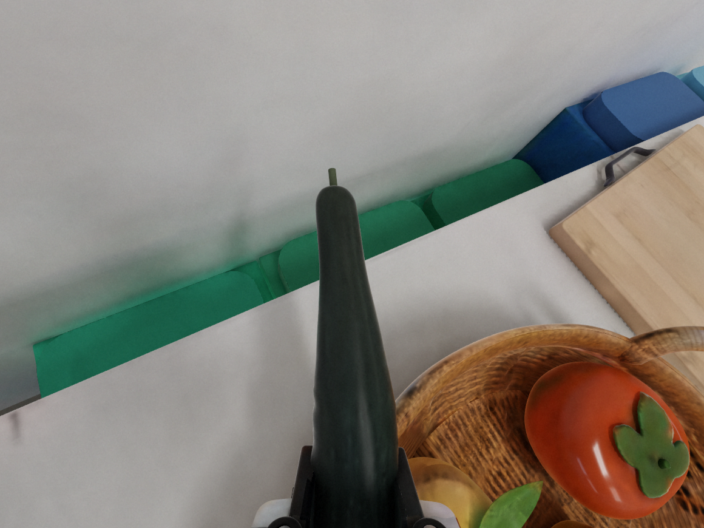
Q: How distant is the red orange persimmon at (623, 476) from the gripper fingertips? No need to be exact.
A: About 0.16 metres.
